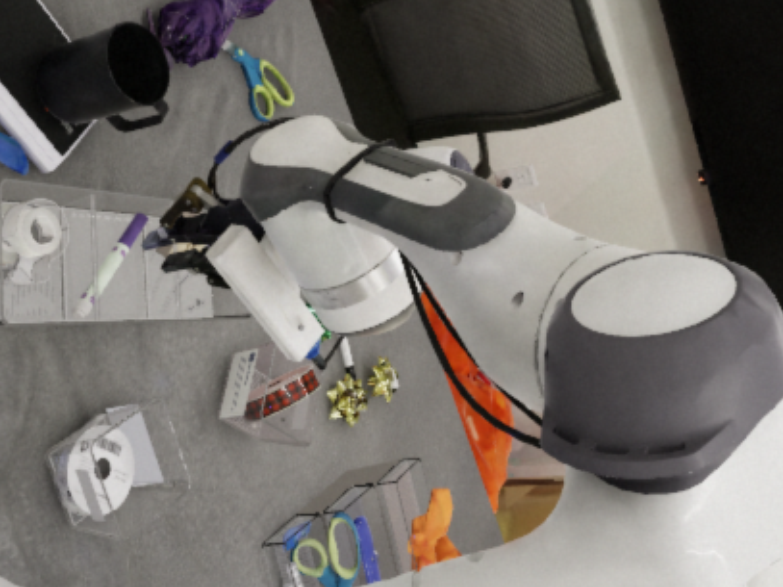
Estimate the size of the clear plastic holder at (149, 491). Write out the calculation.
Physical size ≈ 10.9 cm
Edges: (101, 419), (141, 531)
Size in the image = √((141 - 101)² + (531 - 419)²) = 119 px
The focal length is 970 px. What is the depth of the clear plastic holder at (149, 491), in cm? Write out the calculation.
Depth = focal length × physical size / size in the image = 970 × 10.9 / 119 = 88.8 cm
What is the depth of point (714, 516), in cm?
36.2
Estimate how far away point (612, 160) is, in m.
2.633
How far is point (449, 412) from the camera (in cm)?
158.7
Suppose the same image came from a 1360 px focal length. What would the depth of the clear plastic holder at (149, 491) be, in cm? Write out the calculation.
Depth = focal length × physical size / size in the image = 1360 × 10.9 / 119 = 124.6 cm
